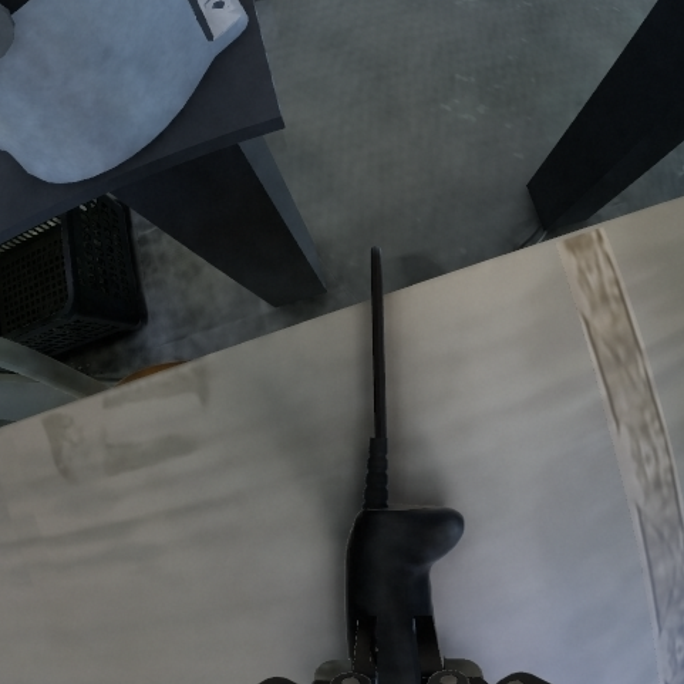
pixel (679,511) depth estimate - 0.19 m.
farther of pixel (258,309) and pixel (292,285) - Pixel (258,309).
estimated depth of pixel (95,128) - 0.19 m.
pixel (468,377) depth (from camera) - 0.20 m.
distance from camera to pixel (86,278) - 0.78 m.
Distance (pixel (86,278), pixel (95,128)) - 0.69 m.
